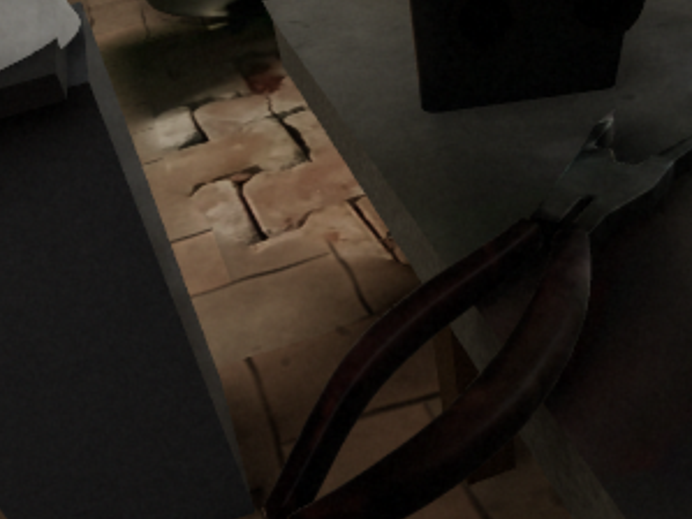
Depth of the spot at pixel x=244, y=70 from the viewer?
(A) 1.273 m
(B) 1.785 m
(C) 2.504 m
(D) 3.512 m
A
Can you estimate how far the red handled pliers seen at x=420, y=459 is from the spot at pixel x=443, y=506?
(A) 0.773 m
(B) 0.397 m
B
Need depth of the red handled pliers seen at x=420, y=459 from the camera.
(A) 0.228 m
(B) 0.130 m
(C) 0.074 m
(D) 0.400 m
B
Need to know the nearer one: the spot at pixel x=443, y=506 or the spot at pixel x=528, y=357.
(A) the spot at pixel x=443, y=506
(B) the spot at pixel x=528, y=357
B
